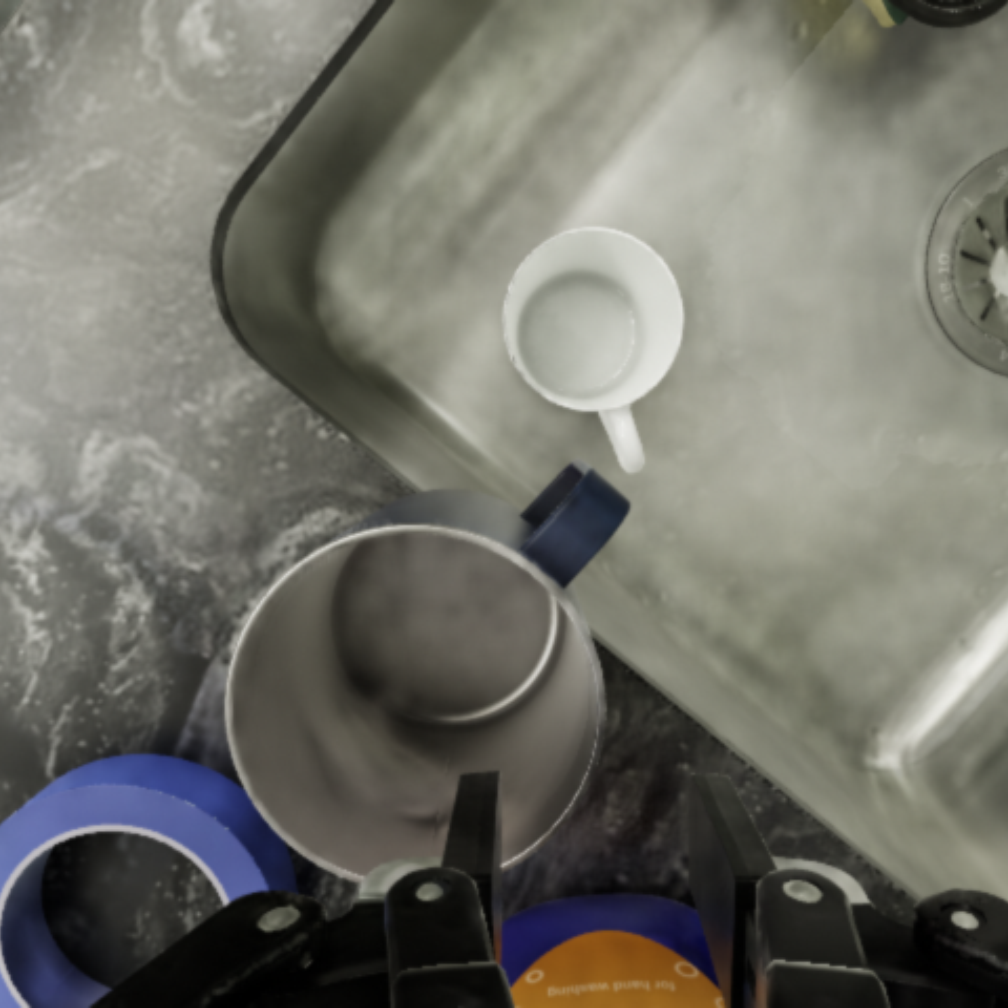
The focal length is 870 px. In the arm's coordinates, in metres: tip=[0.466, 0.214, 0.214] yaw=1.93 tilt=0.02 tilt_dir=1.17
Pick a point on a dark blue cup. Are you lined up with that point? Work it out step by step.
Dark blue cup: at (358, 677)
Going straight down, the gripper lands at: (563, 632)
Gap right in the image ≈ -0.069 m
Gap up in the image ≈ -0.016 m
Image right, in the arm's axes = (cos(yaw), sin(yaw)) = (cos(1.93), sin(1.93)) = (-0.352, 0.936)
Image up, in the arm's axes = (-sin(yaw), cos(yaw)) = (-0.936, -0.352)
Move = gap right · image right + gap up · image up = -0.069 · (-0.352, 0.936) + (-0.016) · (-0.936, -0.352) = (0.039, -0.059) m
Target = tip + move = (0.466, 0.214) + (0.039, -0.059) = (0.505, 0.155) m
Length of the move = √(0.039² + (-0.059)²) = 0.071 m
Lined up (within 0.02 m)? 0.071 ≥ 0.02, so no
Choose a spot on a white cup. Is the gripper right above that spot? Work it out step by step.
White cup: at (612, 295)
Going straight down, the gripper lands at: (563, 632)
Gap right in the image ≈ 0.030 m
Gap up in the image ≈ 0.128 m
Image right, in the arm's axes = (cos(yaw), sin(yaw)) = (cos(1.93), sin(1.93)) = (-0.352, 0.936)
Image up, in the arm's axes = (-sin(yaw), cos(yaw)) = (-0.936, -0.352)
Move = gap right · image right + gap up · image up = 0.030 · (-0.352, 0.936) + 0.128 · (-0.936, -0.352) = (-0.130, -0.017) m
Target = tip + move = (0.466, 0.214) + (-0.130, -0.017) = (0.336, 0.197) m
Length of the move = √((-0.130)² + (-0.017)²) = 0.131 m
Lined up (within 0.02 m)? 0.131 ≥ 0.02, so no
